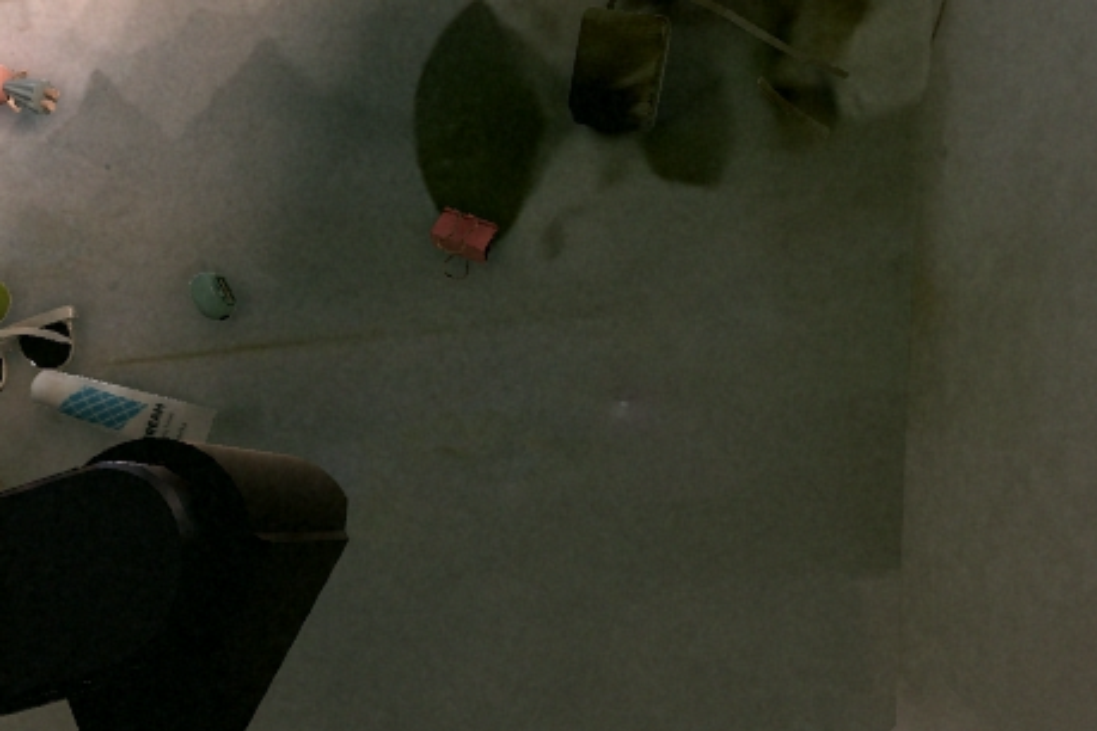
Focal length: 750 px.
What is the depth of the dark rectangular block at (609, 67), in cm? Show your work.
Actual span ~ 6.2 cm
Endpoints: (573, 62), (661, 76)
Span in the image = sqrt((661 - 573)**2 + (76 - 62)**2) = 89 px
Distance from the camera = focal length * actual span / span in the image = 750 * 6.2 / 89 = 52.2 cm
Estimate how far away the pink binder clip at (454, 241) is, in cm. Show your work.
Actual span ~ 4.5 cm
Endpoints: (430, 233), (489, 253)
Span in the image = sqrt((489 - 430)**2 + (253 - 233)**2) = 62 px
Distance from the camera = focal length * actual span / span in the image = 750 * 4.5 / 62 = 54.4 cm
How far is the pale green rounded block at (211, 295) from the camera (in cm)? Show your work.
Actual span ~ 3.6 cm
Endpoints: (200, 274), (225, 320)
Span in the image = sqrt((225 - 200)**2 + (320 - 274)**2) = 52 px
Distance from the camera = focal length * actual span / span in the image = 750 * 3.6 / 52 = 51.9 cm
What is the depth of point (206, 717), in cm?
31.2
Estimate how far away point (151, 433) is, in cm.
55.6
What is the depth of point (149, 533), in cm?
28.1
